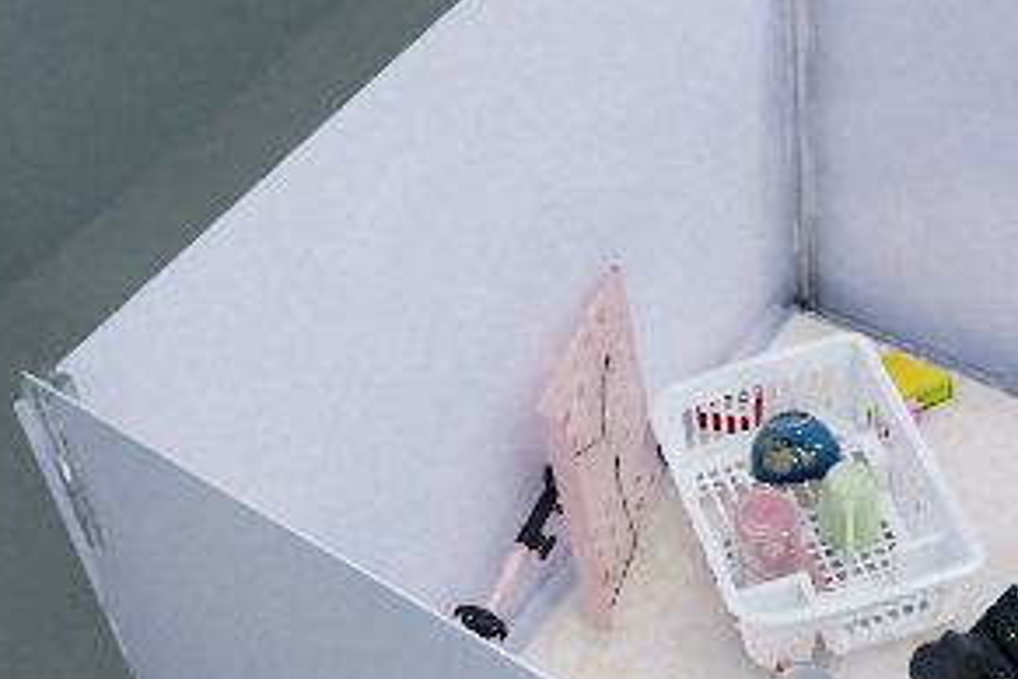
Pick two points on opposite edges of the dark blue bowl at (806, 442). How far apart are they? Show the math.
Physical size ~ 11.5 cm
Edges: (752, 446), (839, 446)
Size in the image = 839 - 752 = 87 px
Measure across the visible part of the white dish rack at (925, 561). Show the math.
Physical size ~ 41.9 cm
Edges: (761, 353), (881, 643)
Size in the image = sqrt((881 - 761)**2 + (643 - 353)**2) = 314 px
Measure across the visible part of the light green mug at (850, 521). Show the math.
Physical size ~ 12.7 cm
Edges: (850, 462), (850, 562)
Size in the image = 562 - 462 = 100 px
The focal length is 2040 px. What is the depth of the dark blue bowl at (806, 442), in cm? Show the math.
Distance = focal length * physical size / size in the image = 2040 * 11.5 / 87 = 269.7 cm
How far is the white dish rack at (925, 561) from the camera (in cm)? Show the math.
Distance = focal length * physical size / size in the image = 2040 * 41.9 / 314 = 272.2 cm
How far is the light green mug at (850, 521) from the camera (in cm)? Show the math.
Distance = focal length * physical size / size in the image = 2040 * 12.7 / 100 = 259.1 cm
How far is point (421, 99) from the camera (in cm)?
201.7
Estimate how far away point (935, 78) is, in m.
2.612
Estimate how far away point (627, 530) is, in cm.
271.5
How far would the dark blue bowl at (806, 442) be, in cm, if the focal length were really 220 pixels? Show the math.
Distance = focal length * physical size / size in the image = 220 * 11.5 / 87 = 29.1 cm
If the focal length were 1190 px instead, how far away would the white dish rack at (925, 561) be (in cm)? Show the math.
Distance = focal length * physical size / size in the image = 1190 * 41.9 / 314 = 158.8 cm
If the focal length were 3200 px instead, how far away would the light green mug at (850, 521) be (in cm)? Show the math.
Distance = focal length * physical size / size in the image = 3200 * 12.7 / 100 = 406.4 cm
